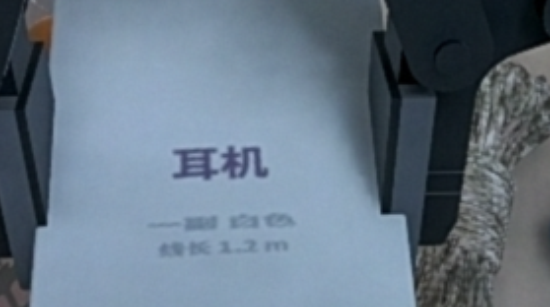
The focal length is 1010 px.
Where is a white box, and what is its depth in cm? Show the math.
Location: (229, 79)
Edges: (31, 284), (411, 270)
Span in pixels = sqrt((411 - 31)^2 + (284 - 270)^2) = 380 px
Physical span ≈ 5.9 cm
Distance = focal length * physical span / span in pixels = 1010 * 5.9 / 380 = 15.7 cm
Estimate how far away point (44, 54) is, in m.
0.16
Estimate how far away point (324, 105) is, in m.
0.17
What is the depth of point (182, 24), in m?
0.18
